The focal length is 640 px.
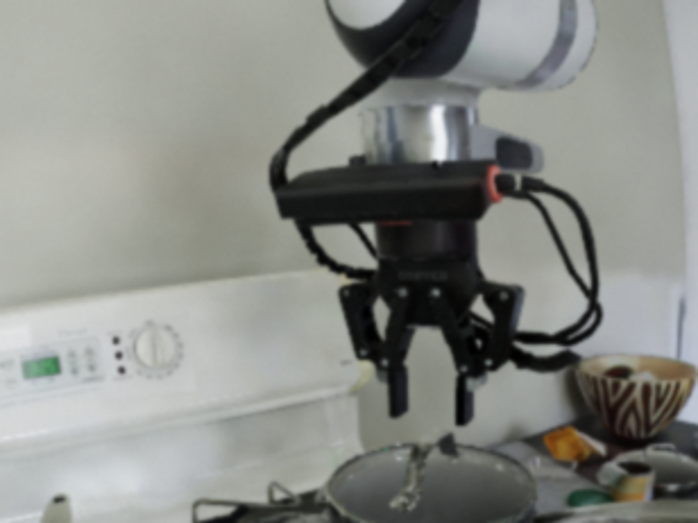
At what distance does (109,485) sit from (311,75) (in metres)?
0.765

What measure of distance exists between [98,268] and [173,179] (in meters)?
0.182

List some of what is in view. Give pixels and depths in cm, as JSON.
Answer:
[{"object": "glass pot lid", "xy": [379, 499], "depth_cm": 44.6}]

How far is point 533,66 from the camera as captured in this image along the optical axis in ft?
1.180

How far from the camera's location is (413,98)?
0.416m

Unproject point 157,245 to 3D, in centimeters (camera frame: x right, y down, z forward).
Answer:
(-29.5, -2.9, 96.6)

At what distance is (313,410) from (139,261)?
35.4 cm

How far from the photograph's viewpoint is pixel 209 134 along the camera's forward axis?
1014 millimetres

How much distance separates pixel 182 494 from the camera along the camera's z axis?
2.473 feet

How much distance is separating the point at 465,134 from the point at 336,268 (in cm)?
14.6

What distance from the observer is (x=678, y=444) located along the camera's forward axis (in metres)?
1.303

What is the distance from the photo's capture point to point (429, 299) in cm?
45.7

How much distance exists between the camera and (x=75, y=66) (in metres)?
0.893

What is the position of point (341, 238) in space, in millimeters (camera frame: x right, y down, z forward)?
(-14, -41, 1152)

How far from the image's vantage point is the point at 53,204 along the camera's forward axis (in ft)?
2.873
